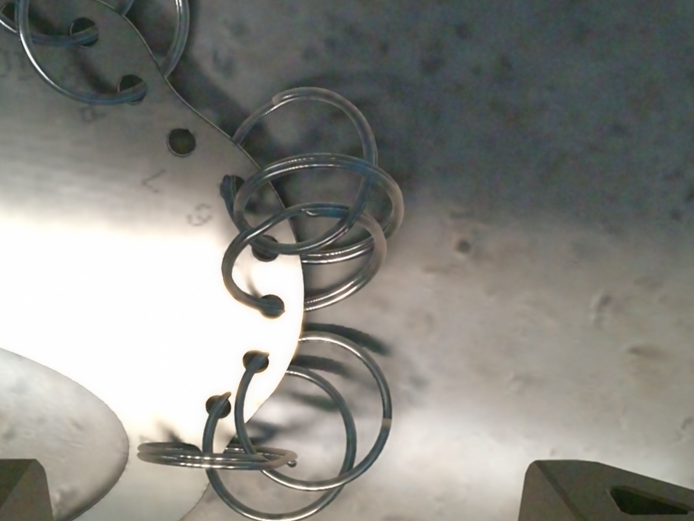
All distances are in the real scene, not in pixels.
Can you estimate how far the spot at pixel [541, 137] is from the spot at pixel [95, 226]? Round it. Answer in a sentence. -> From the spot at pixel [95, 226] to the spot at pixel [541, 137] it is 6 cm.
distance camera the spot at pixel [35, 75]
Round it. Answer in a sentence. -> The depth of the spot at pixel [35, 75] is 13 cm.
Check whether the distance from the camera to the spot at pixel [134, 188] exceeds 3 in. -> yes
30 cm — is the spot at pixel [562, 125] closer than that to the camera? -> yes
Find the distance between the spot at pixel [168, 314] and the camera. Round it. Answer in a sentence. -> The spot at pixel [168, 314] lies at roughly 14 cm from the camera.
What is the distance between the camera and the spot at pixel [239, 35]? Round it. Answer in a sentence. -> The estimated depth of the spot at pixel [239, 35] from the camera is 14 cm.
